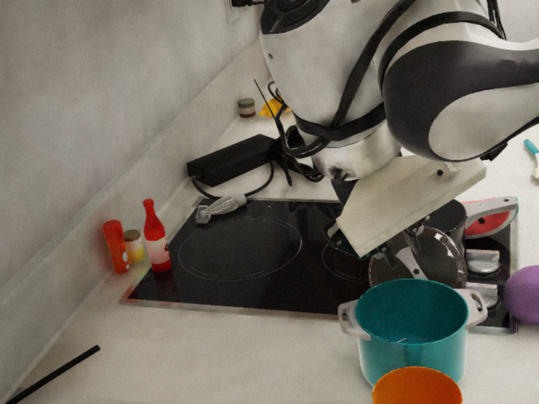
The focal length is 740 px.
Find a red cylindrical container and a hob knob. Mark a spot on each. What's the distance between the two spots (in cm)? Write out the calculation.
Red cylindrical container: at (118, 252), depth ≈ 101.1 cm
Hob knob: at (491, 262), depth ≈ 92.8 cm
Difference across the image ≈ 48.5 cm
Depth difference = 101.1 − 92.8 = 8.3 cm
Total distance = √(difference across the image² + depth difference²) = √(48.5² + 8.3²) = 49.2 cm
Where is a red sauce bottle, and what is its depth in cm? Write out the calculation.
Position in the image: (160, 258)
Edges: (147, 198), (163, 272)
Apparent span = √((163 − 147)² + (272 − 198)²) = 76 px
Actual span ≈ 10.7 cm
Depth = focal length × actual span ÷ apparent span = 740 × 10.7 ÷ 76 = 104.2 cm
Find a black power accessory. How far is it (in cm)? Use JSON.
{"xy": [253, 158], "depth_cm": 127.9}
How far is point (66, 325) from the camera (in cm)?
93.1
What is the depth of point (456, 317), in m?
0.779
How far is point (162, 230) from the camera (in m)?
0.987
